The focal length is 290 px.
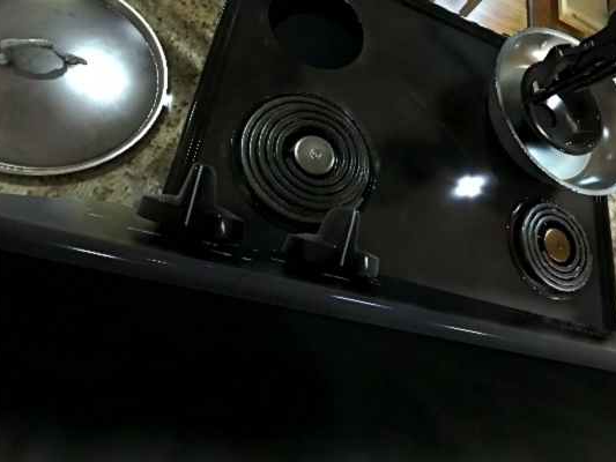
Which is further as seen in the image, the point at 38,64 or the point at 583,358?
the point at 38,64

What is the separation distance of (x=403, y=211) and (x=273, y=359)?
16.08 inches

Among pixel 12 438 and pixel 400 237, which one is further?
pixel 400 237

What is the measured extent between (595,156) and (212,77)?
700 millimetres

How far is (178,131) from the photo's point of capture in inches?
16.66

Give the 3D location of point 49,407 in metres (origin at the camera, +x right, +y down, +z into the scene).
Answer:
(-0.057, 0.039, 0.060)

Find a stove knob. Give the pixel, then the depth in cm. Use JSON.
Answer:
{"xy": [336, 232], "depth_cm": 13.7}

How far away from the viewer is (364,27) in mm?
503

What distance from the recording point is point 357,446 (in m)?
0.080

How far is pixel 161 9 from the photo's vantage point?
453 mm

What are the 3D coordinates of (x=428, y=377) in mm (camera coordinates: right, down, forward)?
(35, 43, 87)

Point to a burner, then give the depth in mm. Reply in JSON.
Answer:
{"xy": [318, 158], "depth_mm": 391}

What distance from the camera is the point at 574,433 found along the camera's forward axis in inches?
3.99

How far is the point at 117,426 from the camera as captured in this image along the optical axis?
63 mm

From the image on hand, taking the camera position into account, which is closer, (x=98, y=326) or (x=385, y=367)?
(x=98, y=326)

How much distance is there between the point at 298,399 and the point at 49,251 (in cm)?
7.0

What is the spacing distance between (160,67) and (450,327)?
511 mm

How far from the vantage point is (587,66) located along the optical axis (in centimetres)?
41.2

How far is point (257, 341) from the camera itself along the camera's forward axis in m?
0.074
